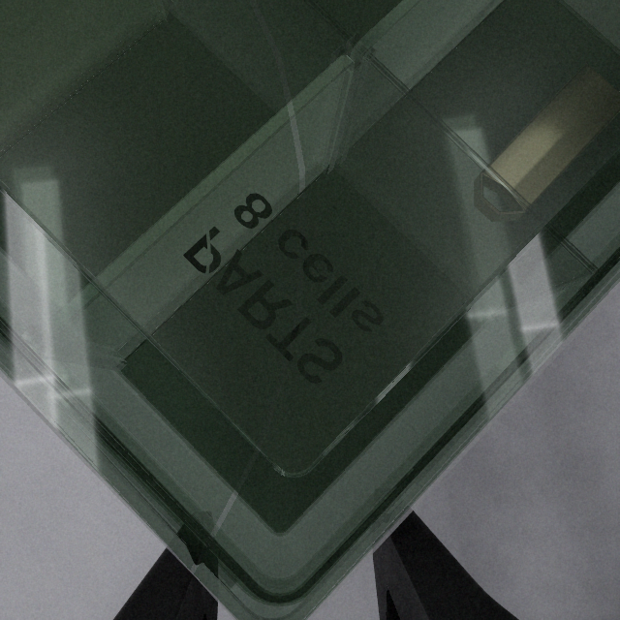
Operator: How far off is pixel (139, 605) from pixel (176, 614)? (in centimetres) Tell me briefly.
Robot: Somewhere around 0.5 cm.
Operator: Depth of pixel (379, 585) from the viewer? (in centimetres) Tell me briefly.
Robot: The camera is 10.4 cm from pixel (379, 585).
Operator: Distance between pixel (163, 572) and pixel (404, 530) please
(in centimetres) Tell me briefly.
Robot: I get 3.2 cm.
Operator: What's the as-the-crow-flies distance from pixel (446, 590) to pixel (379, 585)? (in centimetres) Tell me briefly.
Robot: About 3.2 cm.
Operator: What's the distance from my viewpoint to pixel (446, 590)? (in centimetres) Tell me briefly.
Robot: About 7.5 cm.
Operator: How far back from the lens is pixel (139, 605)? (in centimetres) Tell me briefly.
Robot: Its depth is about 7.9 cm.
